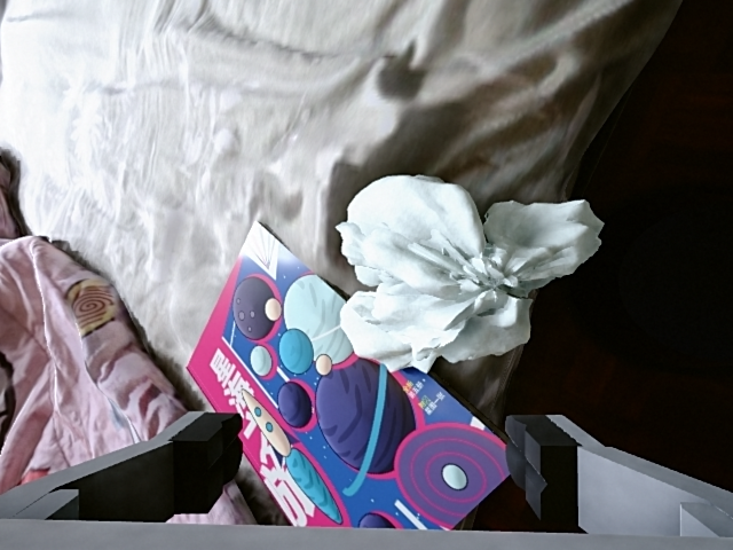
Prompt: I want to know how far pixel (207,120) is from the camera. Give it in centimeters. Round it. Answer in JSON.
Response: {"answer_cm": 24}

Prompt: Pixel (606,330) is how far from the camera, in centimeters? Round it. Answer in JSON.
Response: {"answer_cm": 41}

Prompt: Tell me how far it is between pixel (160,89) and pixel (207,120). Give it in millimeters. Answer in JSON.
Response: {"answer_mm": 94}

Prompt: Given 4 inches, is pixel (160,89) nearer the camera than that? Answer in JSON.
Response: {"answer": false}

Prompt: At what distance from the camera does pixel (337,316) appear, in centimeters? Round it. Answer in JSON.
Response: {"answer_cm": 17}

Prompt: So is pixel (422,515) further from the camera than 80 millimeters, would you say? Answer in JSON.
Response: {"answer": true}

